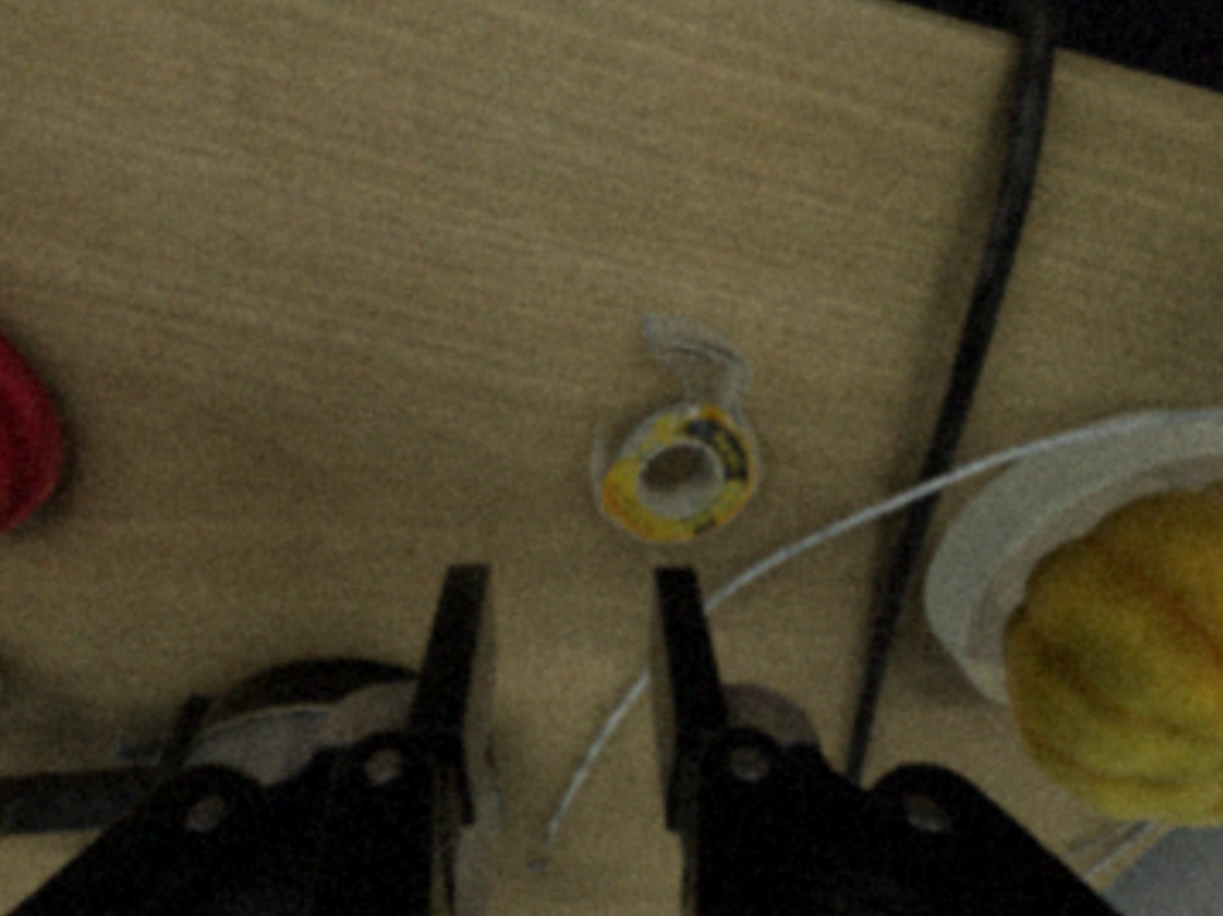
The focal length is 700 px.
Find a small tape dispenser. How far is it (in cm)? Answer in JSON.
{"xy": [712, 387], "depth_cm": 21.6}
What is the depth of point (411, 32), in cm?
17.7
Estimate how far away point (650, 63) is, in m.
0.184
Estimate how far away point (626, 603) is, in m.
0.288
